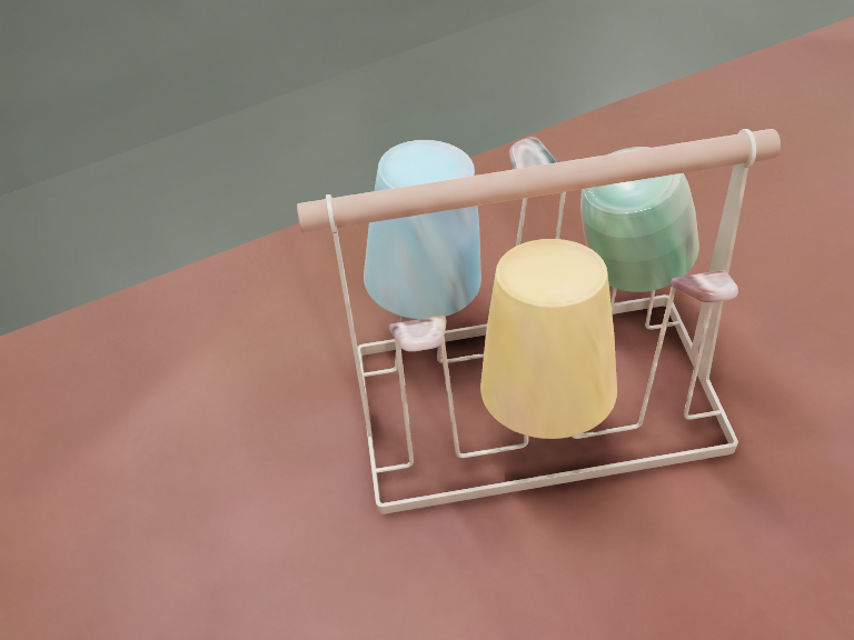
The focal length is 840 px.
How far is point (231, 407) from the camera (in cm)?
56.7
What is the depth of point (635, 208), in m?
0.477
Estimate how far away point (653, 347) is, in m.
0.573
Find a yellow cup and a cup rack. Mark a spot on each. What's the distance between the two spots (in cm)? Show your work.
Yellow cup: pixel (538, 301), depth ≈ 39.6 cm
Cup rack: pixel (403, 202), depth ≈ 40.0 cm
Offset across the image ≈ 8.0 cm
Depth offset = 40.0 − 39.6 = 0.4 cm
Total distance = √(offset across the image² + depth offset²) = √(8.0² + 0.4²) = 8.0 cm
